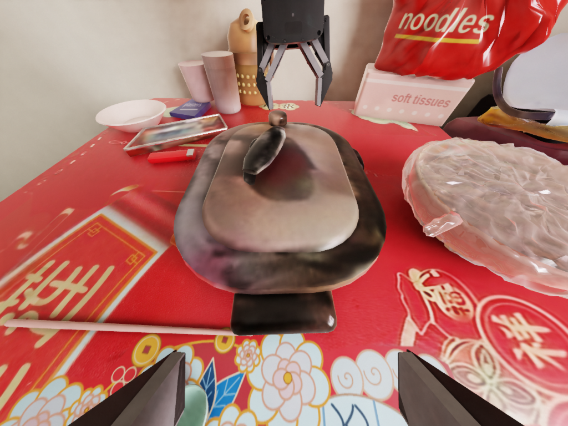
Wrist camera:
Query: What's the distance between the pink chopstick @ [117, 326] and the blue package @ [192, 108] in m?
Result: 0.477m.
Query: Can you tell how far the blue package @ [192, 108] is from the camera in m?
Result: 0.432m.
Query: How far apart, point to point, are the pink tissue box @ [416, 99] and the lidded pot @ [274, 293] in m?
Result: 0.532m.
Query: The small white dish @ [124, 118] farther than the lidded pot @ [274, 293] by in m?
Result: 0.277m.
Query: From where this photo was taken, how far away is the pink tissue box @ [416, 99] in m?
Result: 0.392m.
